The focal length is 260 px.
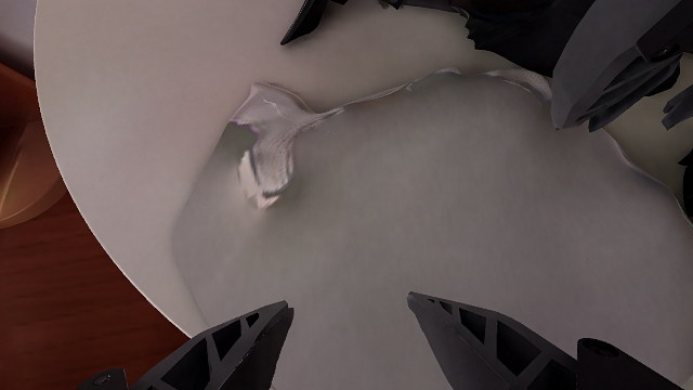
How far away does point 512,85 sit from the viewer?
195mm

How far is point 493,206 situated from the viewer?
0.585 feet

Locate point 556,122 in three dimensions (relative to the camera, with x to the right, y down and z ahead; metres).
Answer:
(0.105, -0.036, 0.129)

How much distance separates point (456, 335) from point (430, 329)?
0.075 feet

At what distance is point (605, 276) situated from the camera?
166 mm

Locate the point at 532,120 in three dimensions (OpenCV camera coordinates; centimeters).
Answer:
(13.5, -5.4, 18.6)

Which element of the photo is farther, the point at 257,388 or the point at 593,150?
the point at 593,150

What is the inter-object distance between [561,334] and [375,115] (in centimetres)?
19.0

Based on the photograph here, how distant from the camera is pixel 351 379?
0.539ft

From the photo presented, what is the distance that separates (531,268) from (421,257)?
2.88 inches

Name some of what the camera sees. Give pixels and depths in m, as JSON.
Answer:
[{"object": "crumpled black cloth", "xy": [298, 27], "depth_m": 0.214}]

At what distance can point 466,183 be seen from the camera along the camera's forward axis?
180 millimetres

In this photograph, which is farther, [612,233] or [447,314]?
[612,233]

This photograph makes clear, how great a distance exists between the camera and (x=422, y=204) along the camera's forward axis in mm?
179

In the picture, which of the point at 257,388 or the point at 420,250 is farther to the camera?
the point at 420,250

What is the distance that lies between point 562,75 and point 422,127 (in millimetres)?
86

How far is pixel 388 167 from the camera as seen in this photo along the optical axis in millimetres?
184

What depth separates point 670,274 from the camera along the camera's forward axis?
0.16m
